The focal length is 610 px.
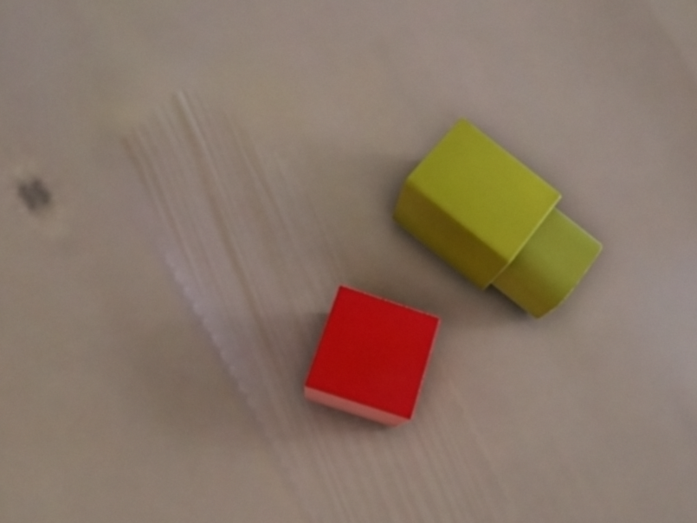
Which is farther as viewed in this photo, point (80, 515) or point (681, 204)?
point (681, 204)

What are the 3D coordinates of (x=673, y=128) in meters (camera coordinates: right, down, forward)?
(0.131, -0.054, 0.237)

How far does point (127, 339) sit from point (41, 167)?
0.065 metres

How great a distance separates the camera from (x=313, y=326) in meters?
0.201

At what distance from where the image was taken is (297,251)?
0.209 m

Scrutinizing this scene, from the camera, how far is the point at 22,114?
0.718 feet

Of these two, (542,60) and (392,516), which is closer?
(392,516)

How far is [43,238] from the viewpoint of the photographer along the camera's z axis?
0.205 m

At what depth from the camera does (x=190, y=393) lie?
192 millimetres

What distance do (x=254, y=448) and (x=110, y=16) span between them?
6.35 inches

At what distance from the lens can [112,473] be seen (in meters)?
0.184

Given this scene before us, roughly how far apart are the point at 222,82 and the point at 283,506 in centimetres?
14.7

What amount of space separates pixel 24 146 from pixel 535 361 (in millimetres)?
184

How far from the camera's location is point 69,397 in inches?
7.47

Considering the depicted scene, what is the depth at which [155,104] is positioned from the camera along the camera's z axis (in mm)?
224

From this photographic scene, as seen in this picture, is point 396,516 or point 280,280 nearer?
point 396,516

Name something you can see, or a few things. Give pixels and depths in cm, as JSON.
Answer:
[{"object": "hollow yellow block", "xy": [454, 193], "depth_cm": 18.5}, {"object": "red cube", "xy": [358, 357], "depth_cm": 16.8}]

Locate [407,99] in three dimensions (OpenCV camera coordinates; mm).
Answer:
(23, -61, 232)
